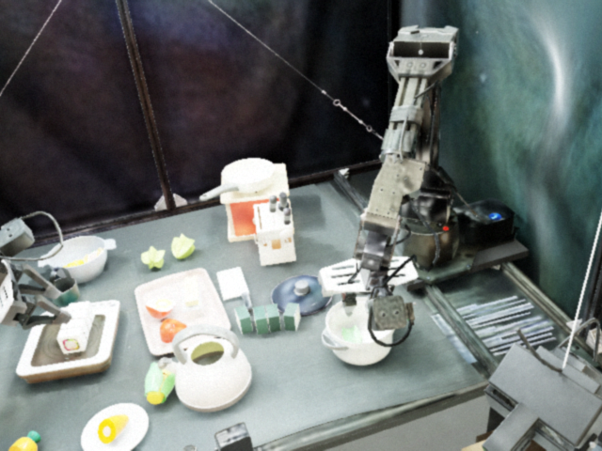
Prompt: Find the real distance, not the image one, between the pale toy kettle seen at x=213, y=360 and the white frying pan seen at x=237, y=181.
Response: around 45.3 cm

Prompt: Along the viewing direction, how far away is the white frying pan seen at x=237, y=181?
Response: around 130.2 cm

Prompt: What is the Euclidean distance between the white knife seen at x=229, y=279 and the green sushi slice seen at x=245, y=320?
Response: around 16.7 cm

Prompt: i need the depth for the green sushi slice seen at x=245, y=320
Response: around 103.0 cm

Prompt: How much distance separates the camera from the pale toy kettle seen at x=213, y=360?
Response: around 99.4 cm

